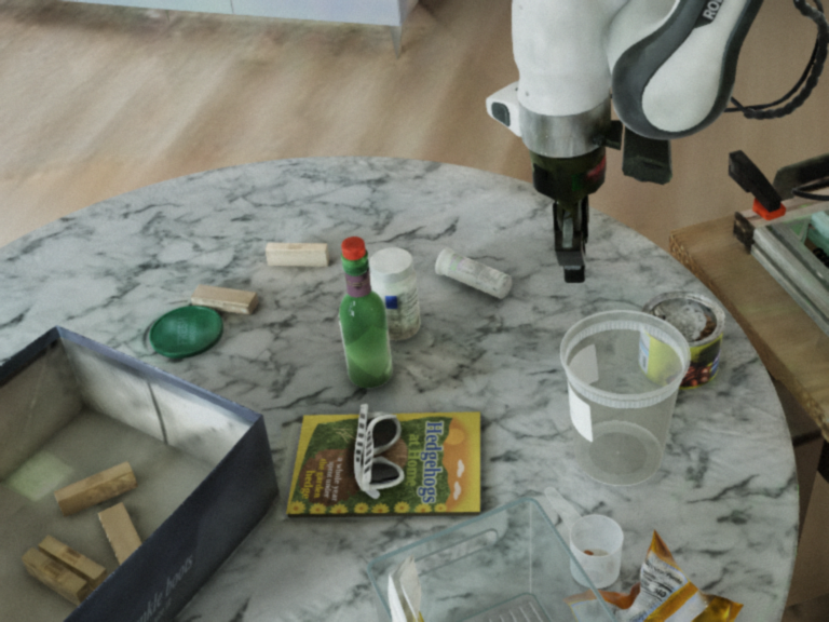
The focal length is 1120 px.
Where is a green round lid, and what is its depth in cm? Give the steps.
Pixel: (176, 342)
Edges: (151, 343), (222, 320)
Size in the image = √((222 - 151)² + (343 - 320)²) = 75 px
True size ≈ 8.4 cm
Depth = focal length · true size / size in the image = 1120 · 8.4 / 75 = 125.4 cm
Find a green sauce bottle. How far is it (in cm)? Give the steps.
Pixel: (374, 372)
Edges: (339, 322), (386, 316)
Size in the image = √((386 - 339)² + (322 - 316)²) = 47 px
True size ≈ 4.9 cm
Depth = focal length · true size / size in the image = 1120 · 4.9 / 47 = 116.8 cm
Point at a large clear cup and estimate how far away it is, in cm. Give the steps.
Pixel: (615, 372)
Edges: (590, 475), (637, 311)
Size in the image = √((637 - 590)² + (475 - 311)²) = 171 px
True size ≈ 16.4 cm
Depth = focal length · true size / size in the image = 1120 · 16.4 / 171 = 107.4 cm
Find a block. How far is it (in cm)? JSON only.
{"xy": [82, 591], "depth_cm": 100.1}
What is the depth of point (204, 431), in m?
1.10
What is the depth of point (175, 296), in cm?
134.7
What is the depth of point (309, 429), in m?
1.15
